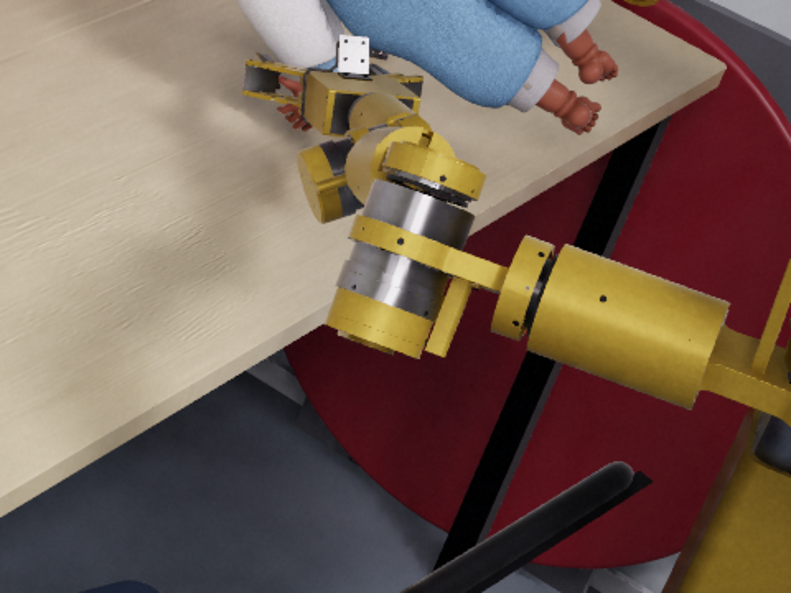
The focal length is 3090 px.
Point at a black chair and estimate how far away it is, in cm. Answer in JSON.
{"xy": [544, 532], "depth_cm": 225.3}
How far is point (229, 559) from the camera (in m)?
3.611
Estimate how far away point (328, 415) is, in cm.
383.3
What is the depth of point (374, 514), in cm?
378.8
